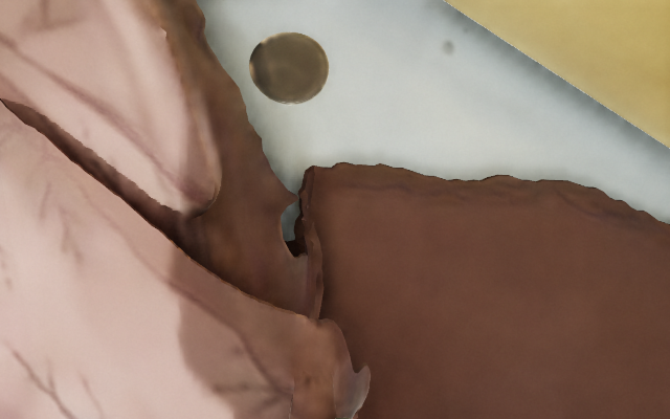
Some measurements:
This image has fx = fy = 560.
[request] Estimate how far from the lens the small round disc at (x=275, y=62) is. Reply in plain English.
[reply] It's roughly 18.5 cm from the lens.
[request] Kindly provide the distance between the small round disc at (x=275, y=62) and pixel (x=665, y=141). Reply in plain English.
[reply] That's roughly 12.3 cm.
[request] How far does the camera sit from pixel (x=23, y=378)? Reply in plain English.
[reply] Estimated at 13.9 cm.
